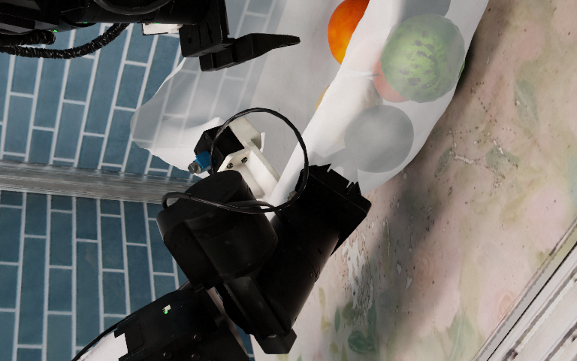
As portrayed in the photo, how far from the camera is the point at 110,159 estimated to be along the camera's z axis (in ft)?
4.650

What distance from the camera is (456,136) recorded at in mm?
740

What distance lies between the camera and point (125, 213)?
142.2 centimetres

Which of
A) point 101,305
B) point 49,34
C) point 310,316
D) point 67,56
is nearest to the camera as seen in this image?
point 49,34

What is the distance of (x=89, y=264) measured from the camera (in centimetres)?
130.9

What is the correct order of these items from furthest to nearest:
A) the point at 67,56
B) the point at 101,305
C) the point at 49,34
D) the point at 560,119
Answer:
the point at 101,305
the point at 67,56
the point at 49,34
the point at 560,119

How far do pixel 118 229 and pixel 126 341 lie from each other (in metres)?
0.793

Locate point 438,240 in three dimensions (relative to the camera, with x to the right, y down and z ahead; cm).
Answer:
(13.6, 5.4, 75.1)

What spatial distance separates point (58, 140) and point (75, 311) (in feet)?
0.993

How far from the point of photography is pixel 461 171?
0.726 metres

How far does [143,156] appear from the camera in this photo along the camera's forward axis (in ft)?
4.683

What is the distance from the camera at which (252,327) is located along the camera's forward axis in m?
0.615

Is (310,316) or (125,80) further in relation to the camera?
(125,80)

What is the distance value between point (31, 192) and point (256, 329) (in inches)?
34.64

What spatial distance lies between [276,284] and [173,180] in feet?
2.897

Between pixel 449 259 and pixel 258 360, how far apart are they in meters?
0.522

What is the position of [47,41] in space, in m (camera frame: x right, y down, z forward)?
(-0.189, -0.109, 0.646)

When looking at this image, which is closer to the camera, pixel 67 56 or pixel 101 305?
pixel 67 56

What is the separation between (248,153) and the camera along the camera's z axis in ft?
2.258

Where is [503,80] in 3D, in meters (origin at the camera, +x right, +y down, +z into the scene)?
(0.178, -0.083, 0.680)

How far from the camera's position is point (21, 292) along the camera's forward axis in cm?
122.9

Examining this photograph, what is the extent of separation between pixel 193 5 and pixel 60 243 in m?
0.774

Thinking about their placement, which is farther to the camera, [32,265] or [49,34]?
[32,265]
